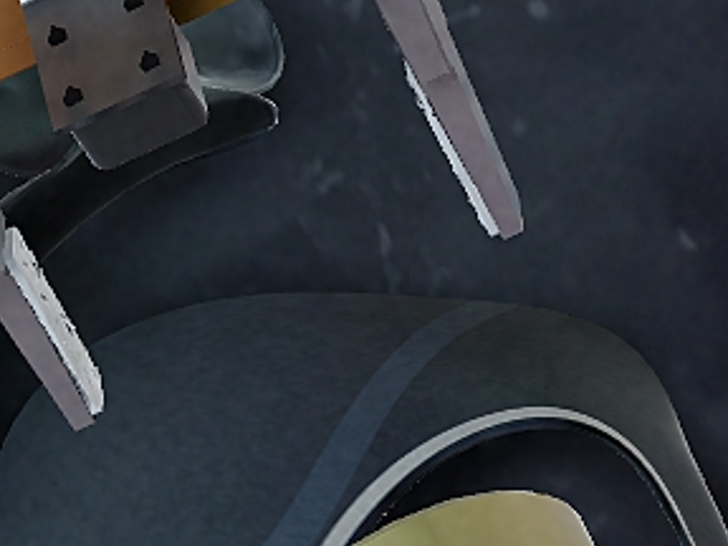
Find the distance between the surface at <180, 367> and the surface at <231, 281>. Answer in a sentence.
=> It comes to 4 cm.
Please verify whether the lens is less than 92 cm from the surface at <180, 367>. Write 1 for yes and 0 for no.
=> 0
Which object has the greater depth, the surface at <231, 281> or the surface at <410, 18>? Tell me briefly.
=> Farther: the surface at <231, 281>
Let me know the depth of the surface at <446, 221>. Tell me briefly.
=> 146 cm.
